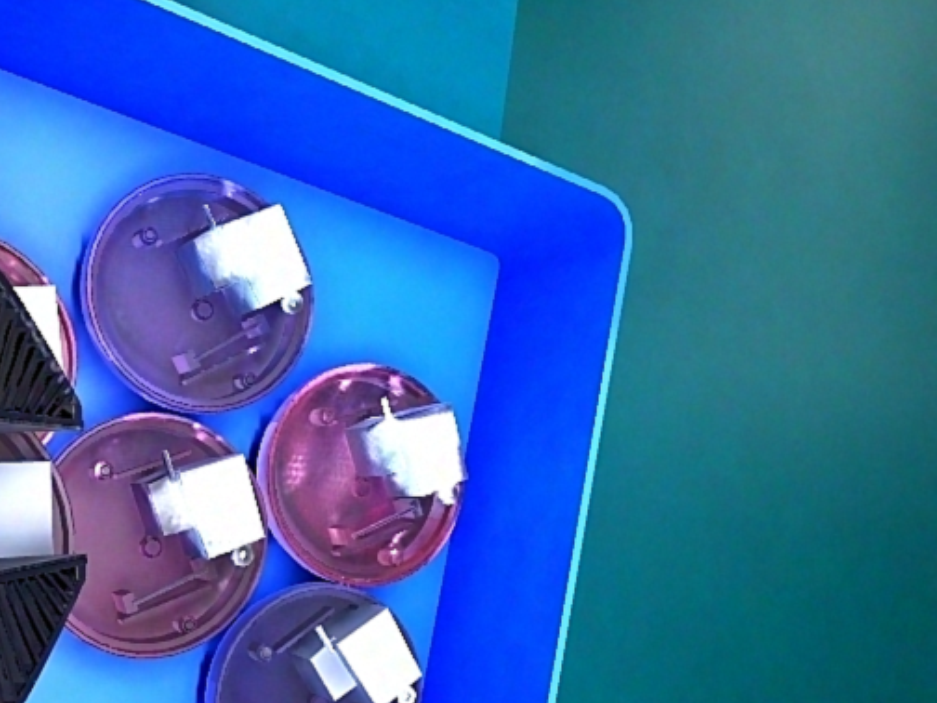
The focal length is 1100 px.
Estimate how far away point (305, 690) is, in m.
0.317
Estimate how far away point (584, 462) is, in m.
0.306
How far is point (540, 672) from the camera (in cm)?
30.2
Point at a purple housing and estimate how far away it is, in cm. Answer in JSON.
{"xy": [214, 302], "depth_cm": 30.7}
